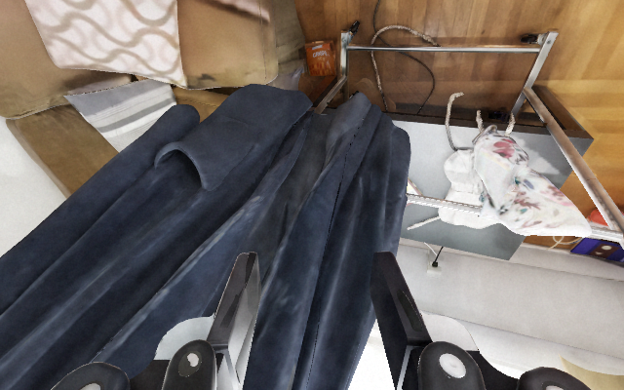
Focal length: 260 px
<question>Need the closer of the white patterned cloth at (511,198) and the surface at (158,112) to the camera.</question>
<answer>white patterned cloth at (511,198)</answer>
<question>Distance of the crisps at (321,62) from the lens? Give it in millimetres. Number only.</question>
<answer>1250</answer>
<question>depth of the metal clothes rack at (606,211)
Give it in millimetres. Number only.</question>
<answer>500</answer>
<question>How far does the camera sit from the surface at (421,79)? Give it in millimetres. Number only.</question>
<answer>1183</answer>
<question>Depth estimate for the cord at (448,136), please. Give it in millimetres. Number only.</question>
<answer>843</answer>
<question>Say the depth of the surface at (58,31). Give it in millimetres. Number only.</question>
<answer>832</answer>
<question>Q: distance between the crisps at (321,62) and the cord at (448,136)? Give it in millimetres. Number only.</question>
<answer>717</answer>
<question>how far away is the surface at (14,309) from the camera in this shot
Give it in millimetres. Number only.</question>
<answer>290</answer>
